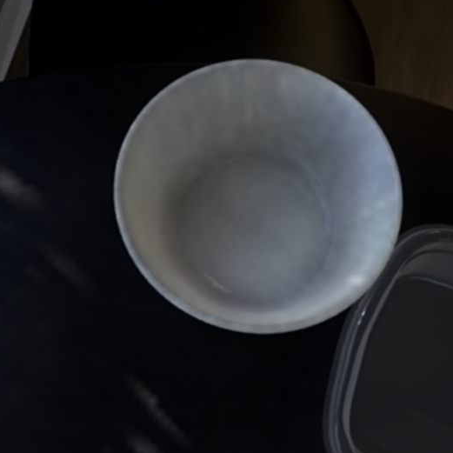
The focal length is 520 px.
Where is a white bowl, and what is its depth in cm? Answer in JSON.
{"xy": [289, 191], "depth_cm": 36.4}
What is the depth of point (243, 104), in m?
0.332
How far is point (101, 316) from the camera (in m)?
0.335
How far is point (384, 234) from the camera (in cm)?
29.7
